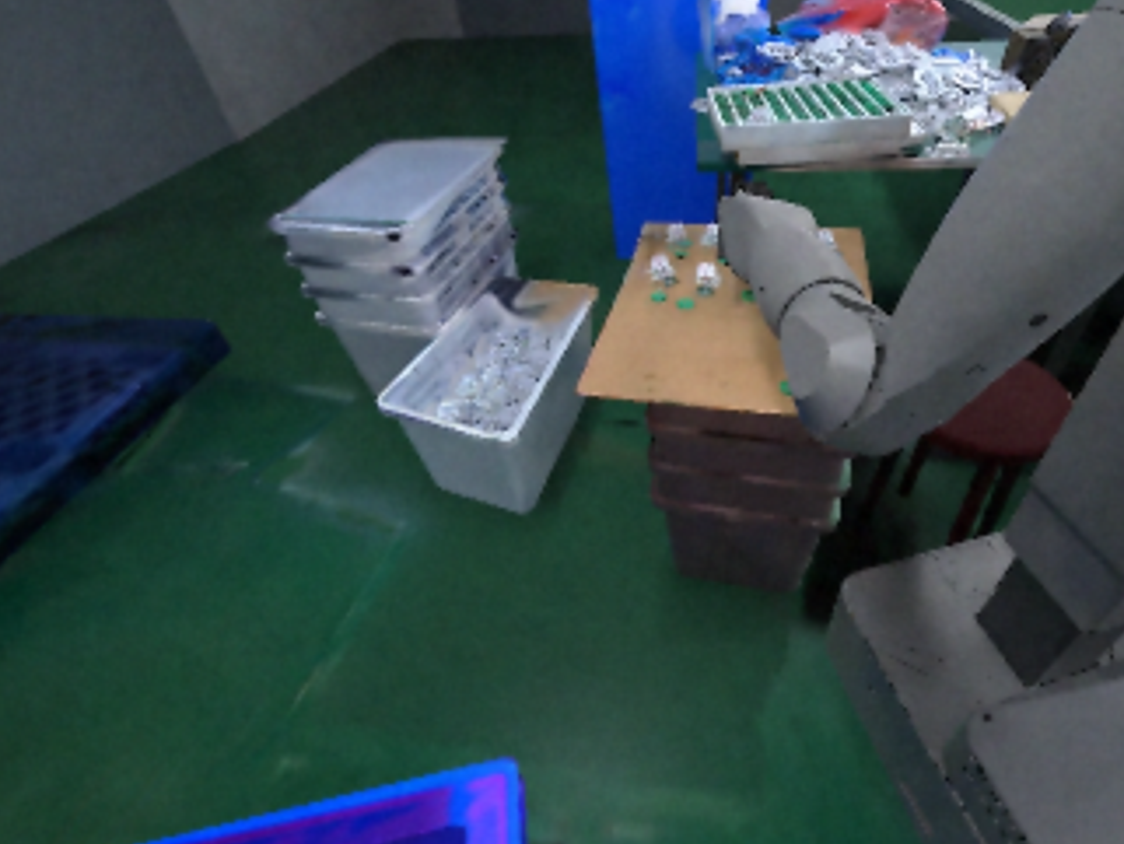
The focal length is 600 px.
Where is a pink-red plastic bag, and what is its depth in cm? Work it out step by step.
Location: (856, 15)
Edge pixels: (798, 3), (948, 21)
Apparent size = √((948 - 798)² + (21 - 3)²) = 151 px
Actual size ≈ 39.0 cm
Depth = focal length × actual size / apparent size = 600 × 39.0 / 151 = 155.0 cm
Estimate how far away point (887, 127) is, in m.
1.114
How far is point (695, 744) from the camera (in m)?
1.091
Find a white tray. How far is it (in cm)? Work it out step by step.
Location: (894, 148)
Edge pixels: (735, 152), (924, 139)
Apparent size = √((924 - 735)² + (152 - 139)²) = 189 px
Actual size ≈ 35.8 cm
Depth = focal length × actual size / apparent size = 600 × 35.8 / 189 = 113.7 cm
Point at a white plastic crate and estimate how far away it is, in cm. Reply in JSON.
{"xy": [390, 267], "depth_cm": 143.4}
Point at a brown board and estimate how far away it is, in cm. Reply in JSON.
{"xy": [670, 355], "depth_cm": 96.2}
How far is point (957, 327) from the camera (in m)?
0.401
